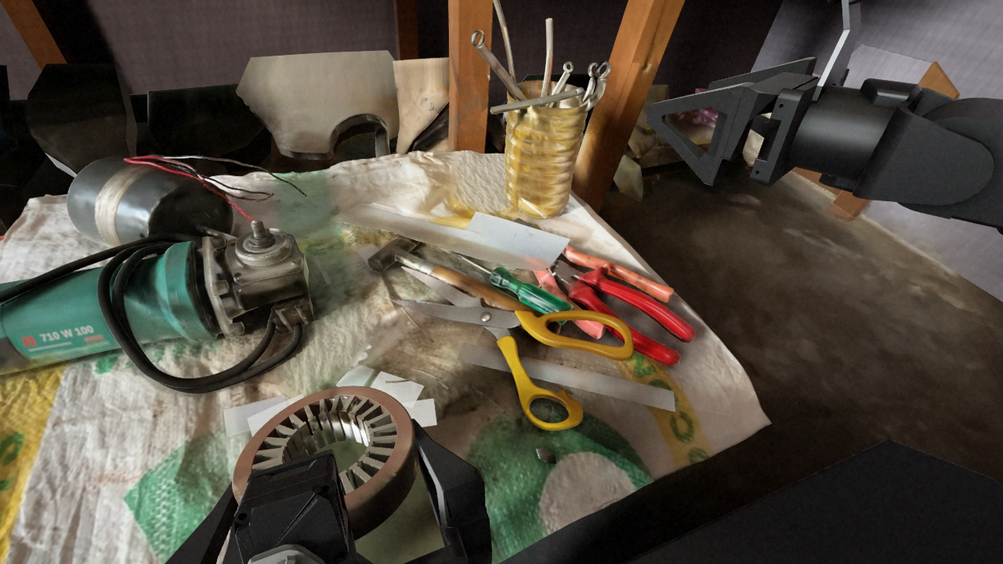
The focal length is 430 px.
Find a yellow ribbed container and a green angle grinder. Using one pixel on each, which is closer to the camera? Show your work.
Yellow ribbed container: at (528, 132), depth ≈ 47.9 cm
Green angle grinder: at (185, 294), depth ≈ 33.2 cm
Comparison: 33.2 < 47.9
Closer to the camera: green angle grinder
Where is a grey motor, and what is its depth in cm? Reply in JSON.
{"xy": [115, 199], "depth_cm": 37.4}
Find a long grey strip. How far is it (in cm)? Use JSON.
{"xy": [554, 370], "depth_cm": 38.2}
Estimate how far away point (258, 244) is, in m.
0.36
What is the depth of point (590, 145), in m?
0.71
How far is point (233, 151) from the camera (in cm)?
108.2
